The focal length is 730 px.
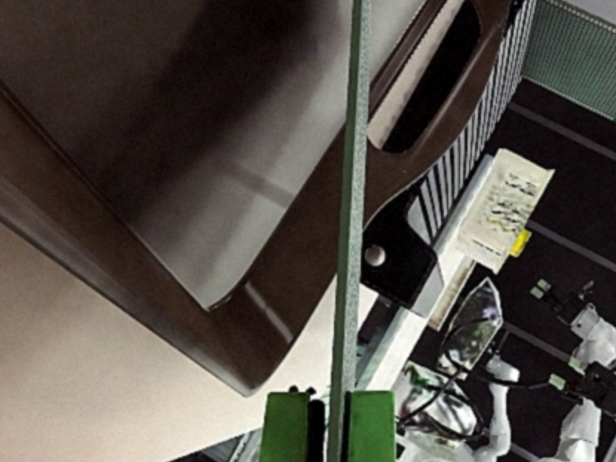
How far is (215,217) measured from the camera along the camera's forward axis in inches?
7.79

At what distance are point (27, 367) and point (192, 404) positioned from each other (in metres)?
0.129

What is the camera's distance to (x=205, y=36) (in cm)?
14.7

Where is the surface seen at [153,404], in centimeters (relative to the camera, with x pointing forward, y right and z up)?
(23.9, -5.0, -5.6)

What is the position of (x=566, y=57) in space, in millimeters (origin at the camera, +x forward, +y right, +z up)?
(425, 154, 104)

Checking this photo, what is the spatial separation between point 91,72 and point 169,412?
16.4 centimetres

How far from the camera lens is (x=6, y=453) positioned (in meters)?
0.166

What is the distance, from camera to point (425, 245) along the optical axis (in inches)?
13.32

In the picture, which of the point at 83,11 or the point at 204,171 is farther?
the point at 204,171

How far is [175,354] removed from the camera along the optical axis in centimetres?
23.4

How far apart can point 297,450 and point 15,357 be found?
71 mm

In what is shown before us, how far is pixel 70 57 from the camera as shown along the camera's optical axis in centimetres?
11.5

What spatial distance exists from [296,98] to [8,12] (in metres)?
0.114

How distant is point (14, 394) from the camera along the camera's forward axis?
0.157m

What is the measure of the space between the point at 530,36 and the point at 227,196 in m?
0.295

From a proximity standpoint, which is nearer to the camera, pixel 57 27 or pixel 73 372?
pixel 57 27

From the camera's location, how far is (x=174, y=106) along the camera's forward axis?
0.149 metres

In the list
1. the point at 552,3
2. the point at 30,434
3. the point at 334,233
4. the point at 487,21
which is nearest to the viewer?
the point at 30,434

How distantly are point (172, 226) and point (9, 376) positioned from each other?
4.8 centimetres

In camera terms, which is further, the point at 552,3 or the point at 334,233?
the point at 552,3

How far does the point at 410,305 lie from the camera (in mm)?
336

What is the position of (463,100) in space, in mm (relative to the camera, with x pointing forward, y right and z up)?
(286, 62, 52)

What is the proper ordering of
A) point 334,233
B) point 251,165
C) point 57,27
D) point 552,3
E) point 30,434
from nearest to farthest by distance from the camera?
point 57,27, point 30,434, point 251,165, point 334,233, point 552,3
